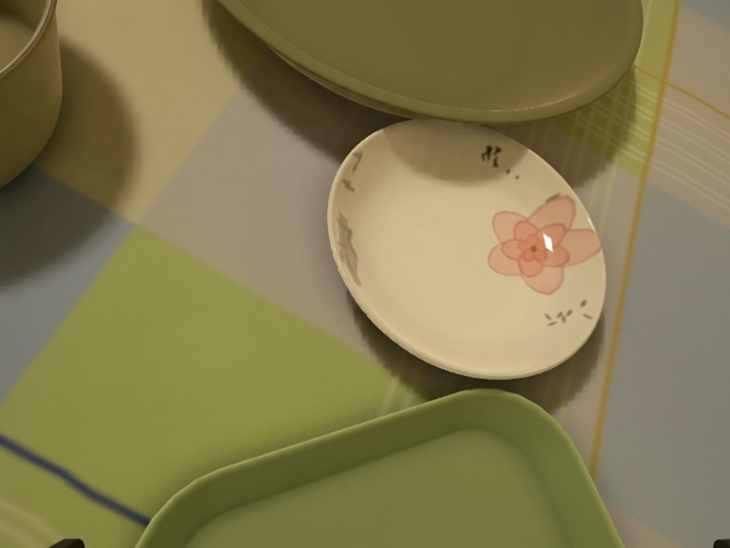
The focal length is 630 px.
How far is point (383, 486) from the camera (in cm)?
18.5
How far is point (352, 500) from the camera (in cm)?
18.1
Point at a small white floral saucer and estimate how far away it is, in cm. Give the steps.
Pixel: (485, 244)
Edges: (360, 142), (572, 354)
Size in the image = √((572 - 360)² + (354 - 142)²) = 300 px
Actual size ≈ 10.0 cm
Distance = focal length · actual size / size in the image = 630 · 10.0 / 300 = 21.0 cm
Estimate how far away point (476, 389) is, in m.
0.193
